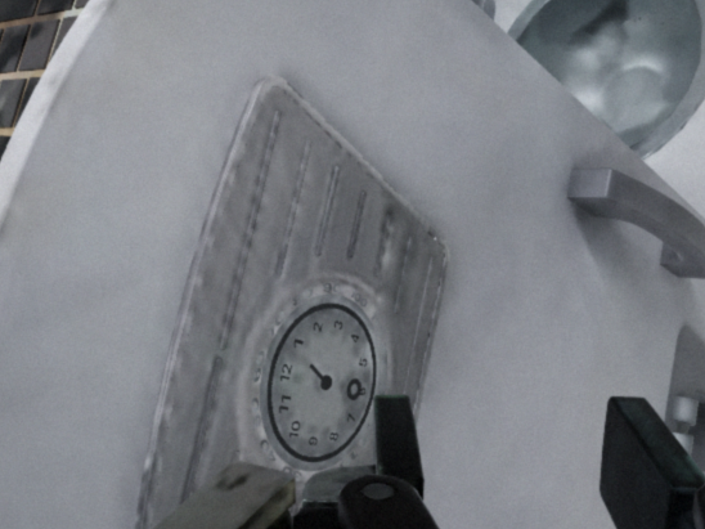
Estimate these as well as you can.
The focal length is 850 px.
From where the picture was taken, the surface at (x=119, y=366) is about 7.0 inches away.
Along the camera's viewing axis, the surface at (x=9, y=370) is 6.3 inches out.
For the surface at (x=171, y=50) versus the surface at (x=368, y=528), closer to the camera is the surface at (x=368, y=528).
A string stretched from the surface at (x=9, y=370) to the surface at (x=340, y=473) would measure 2.7 inches.
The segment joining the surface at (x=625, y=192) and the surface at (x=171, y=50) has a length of 7.8 inches.
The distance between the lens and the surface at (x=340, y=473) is 5.5 inches.
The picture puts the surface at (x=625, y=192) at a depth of 12.6 inches.
